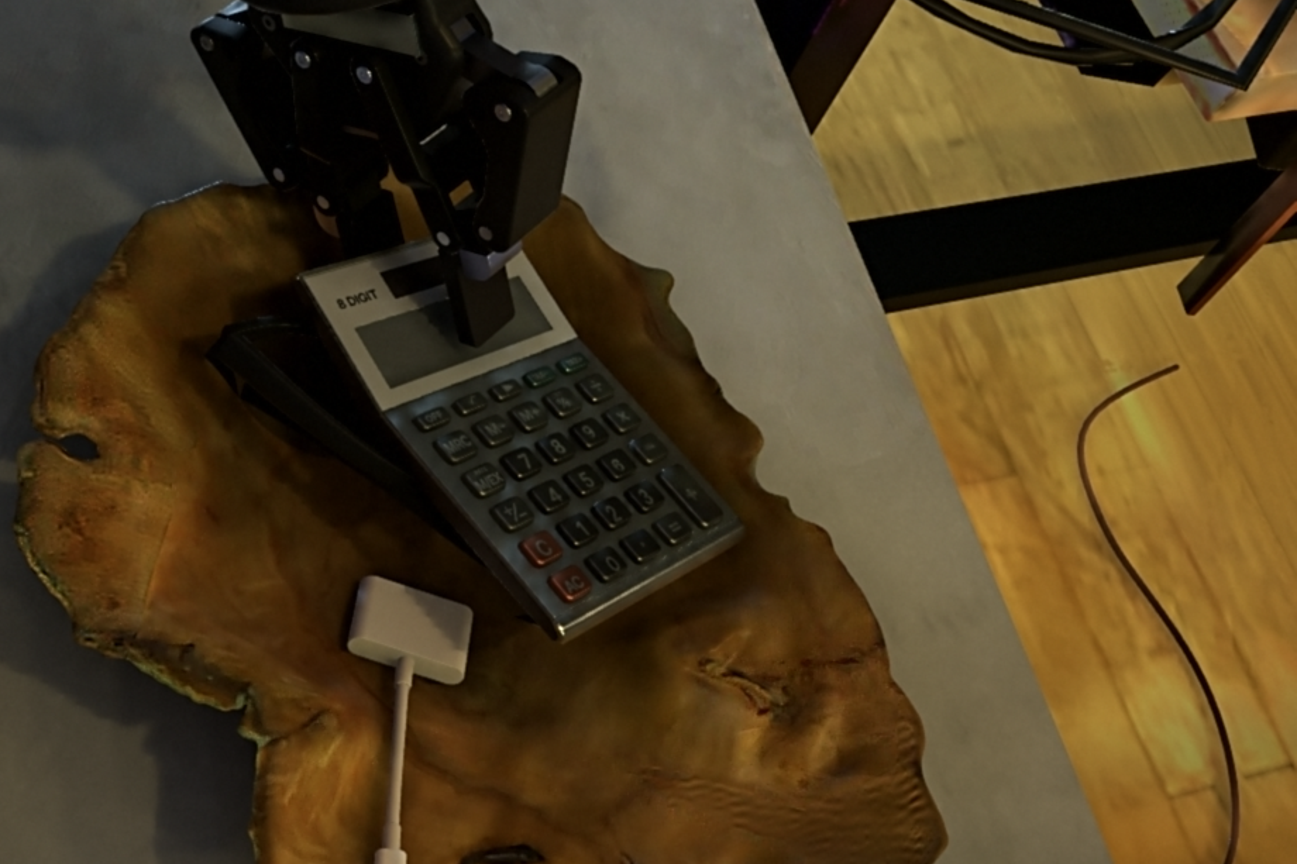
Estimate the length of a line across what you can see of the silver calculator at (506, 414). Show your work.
Actual size ≈ 14.1 cm
Edge pixels: (374, 252), (652, 593)
Apparent size = √((652 − 374)² + (593 − 252)²) = 440 px
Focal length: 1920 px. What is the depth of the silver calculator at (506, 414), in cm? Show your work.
Depth = focal length × actual size ÷ apparent size = 1920 × 14.1 ÷ 440 = 61.5 cm
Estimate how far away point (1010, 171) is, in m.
1.907
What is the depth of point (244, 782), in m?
0.578
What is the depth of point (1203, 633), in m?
1.678
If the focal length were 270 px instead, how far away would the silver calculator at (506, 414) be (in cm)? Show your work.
Depth = focal length × actual size ÷ apparent size = 270 × 14.1 ÷ 440 = 8.7 cm
